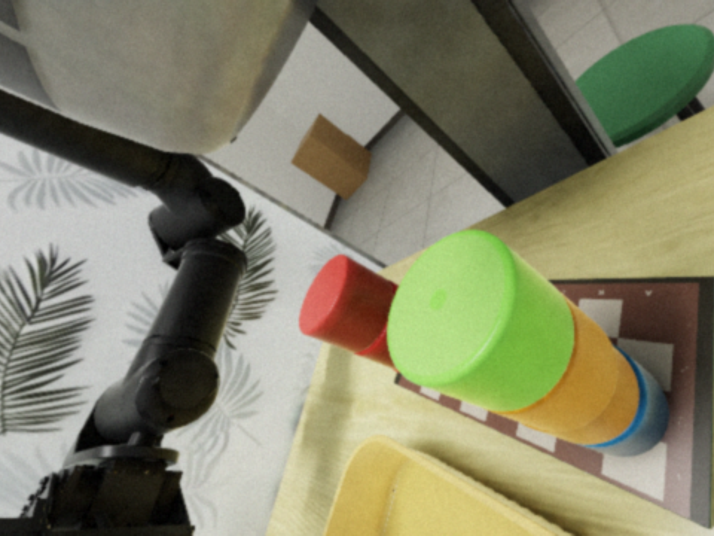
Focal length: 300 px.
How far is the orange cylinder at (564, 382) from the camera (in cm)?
11.1
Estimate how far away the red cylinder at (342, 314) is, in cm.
17.9
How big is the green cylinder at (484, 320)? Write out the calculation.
Actual size ≈ 6.2 cm
Edges: (398, 286), (570, 355)
Size in the image = √((570 - 398)² + (355 - 286)²) = 185 px
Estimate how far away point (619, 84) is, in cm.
69.6
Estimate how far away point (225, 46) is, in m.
0.124
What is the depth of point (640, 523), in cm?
17.1
